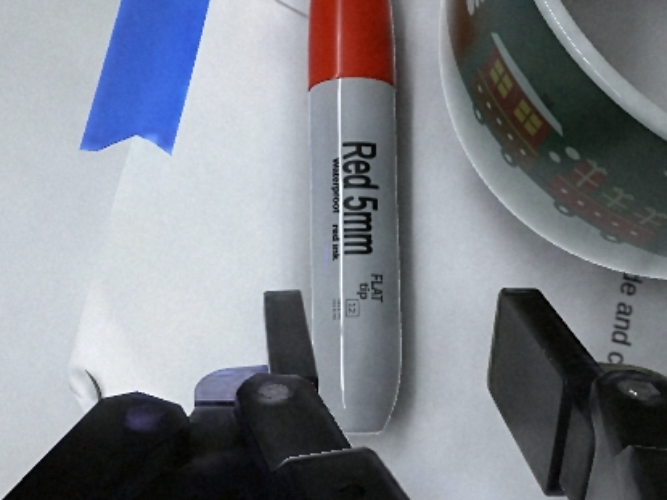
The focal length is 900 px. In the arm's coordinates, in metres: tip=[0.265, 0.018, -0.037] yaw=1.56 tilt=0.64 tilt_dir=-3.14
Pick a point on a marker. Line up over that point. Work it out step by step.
Marker: at (343, 196)
Spot straight below the gripper: (366, 362)
Error right in the image ≈ -0.004 m
Error up in the image ≈ 0.040 m
Image right, in the arm's axes = (cos(yaw), sin(yaw)) = (cos(1.56), sin(1.56)) = (0.011, 1.000)
Image up, in the arm's axes = (-sin(yaw), cos(yaw)) = (-1.000, 0.011)
Move = error right × image right + error up × image up = -0.004 × (0.011, 1.000) + 0.040 × (-1.000, 0.011) = (-0.040, -0.004) m
Goal = tip + move = (0.265, 0.018) + (-0.040, -0.004) = (0.225, 0.014) m
Length of the move = √((-0.040)² + (-0.004)²) = 0.040 m
Lined up before moving (within 0.02 m)? 0.040 ≥ 0.02, so no
